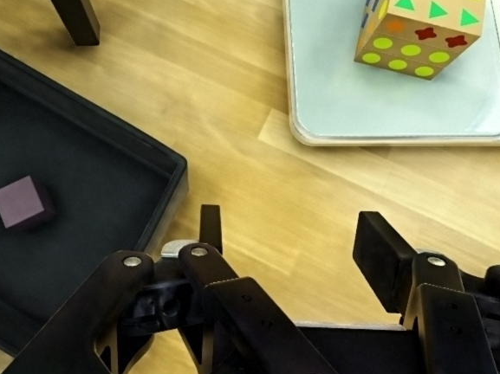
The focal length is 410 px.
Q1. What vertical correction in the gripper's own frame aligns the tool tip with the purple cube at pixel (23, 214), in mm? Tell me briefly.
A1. Shift 30 mm down.

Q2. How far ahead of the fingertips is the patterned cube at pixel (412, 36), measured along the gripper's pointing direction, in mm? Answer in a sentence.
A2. The fingertips would draw level with the patterned cube at pixel (412, 36) after a forward move of 114 mm.

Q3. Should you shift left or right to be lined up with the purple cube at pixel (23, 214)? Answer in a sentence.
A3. Relative to my fingers, the purple cube at pixel (23, 214) is on my left.

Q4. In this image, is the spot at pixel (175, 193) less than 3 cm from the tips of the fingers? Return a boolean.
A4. false

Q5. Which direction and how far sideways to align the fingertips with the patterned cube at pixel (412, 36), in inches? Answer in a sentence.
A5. Seen from the wrist camera, the patterned cube at pixel (412, 36) is offset from the fingertips by 3.6 in to the right.

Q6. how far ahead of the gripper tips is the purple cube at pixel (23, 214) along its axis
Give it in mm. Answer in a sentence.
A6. The approach depth from the fingertips to the purple cube at pixel (23, 214) is about 78 mm.

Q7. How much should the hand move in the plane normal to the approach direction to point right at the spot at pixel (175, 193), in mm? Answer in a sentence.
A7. Move the gripper 51 mm to the left and 12 mm down.

